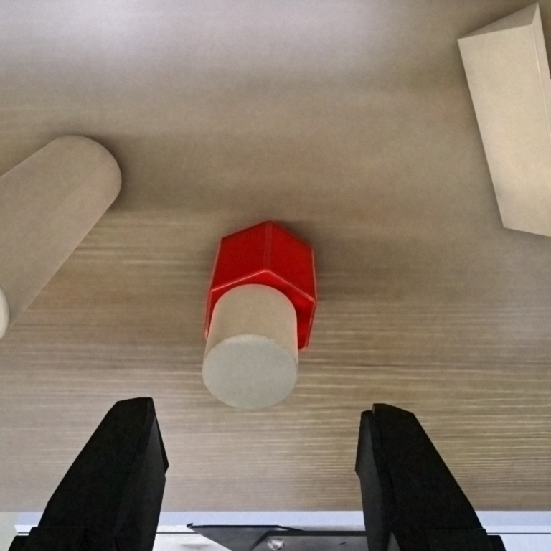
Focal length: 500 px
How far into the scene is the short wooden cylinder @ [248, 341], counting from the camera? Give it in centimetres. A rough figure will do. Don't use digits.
Fourteen centimetres

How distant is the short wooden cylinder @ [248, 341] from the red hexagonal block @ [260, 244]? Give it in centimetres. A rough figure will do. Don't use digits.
Five centimetres

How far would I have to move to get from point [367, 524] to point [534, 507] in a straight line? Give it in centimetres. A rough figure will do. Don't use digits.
Twenty-three centimetres

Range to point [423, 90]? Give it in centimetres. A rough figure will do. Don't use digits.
Eighteen centimetres

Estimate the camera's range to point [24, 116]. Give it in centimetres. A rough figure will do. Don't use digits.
Eighteen centimetres

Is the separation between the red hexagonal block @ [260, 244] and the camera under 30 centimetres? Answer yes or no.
Yes

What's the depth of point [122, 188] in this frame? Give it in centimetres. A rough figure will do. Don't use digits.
Nineteen centimetres

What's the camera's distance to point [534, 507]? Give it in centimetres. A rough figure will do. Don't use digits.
Twenty-nine centimetres

